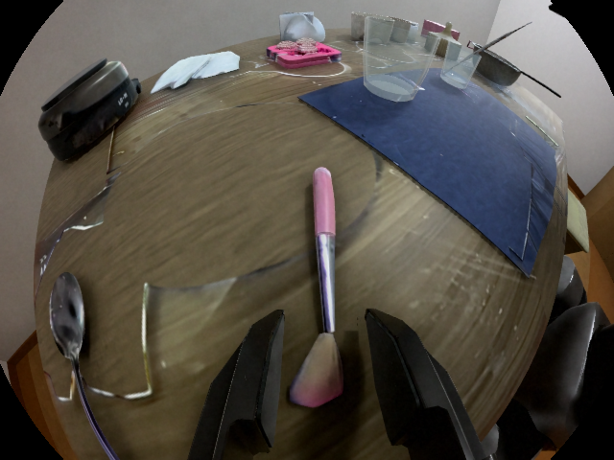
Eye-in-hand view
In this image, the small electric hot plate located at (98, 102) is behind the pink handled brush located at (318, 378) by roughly 6.7cm.
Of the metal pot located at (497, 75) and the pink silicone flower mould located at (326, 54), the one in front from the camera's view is the pink silicone flower mould.
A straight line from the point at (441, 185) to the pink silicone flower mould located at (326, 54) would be 23.0cm long.
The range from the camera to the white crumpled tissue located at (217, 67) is 23.3cm.
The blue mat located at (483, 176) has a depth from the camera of 14.4cm.
